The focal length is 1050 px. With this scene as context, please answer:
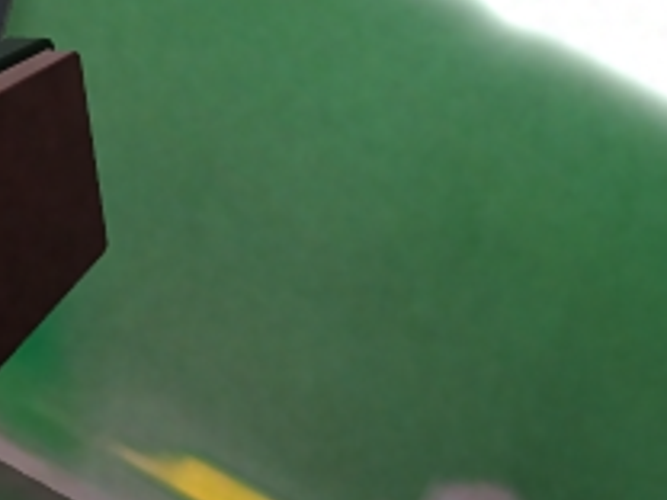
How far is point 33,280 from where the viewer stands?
100 mm

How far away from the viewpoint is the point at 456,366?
0.756 feet

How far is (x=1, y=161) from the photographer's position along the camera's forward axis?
9.4 cm

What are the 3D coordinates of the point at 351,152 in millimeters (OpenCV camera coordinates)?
(5, -21, 233)

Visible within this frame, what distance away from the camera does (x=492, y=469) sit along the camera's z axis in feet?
0.754

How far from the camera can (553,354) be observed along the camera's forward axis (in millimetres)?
225

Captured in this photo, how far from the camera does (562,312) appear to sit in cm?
22.3

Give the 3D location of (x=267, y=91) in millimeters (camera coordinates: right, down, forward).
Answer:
(-13, -34, 237)

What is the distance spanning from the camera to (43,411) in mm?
257

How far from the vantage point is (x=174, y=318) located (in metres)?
0.247

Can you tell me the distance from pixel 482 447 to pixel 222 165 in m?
0.085

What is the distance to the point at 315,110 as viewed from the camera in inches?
9.24

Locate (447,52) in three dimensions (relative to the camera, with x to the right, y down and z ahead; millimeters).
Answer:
(25, -41, 226)

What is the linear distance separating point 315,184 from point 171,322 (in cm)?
4.6
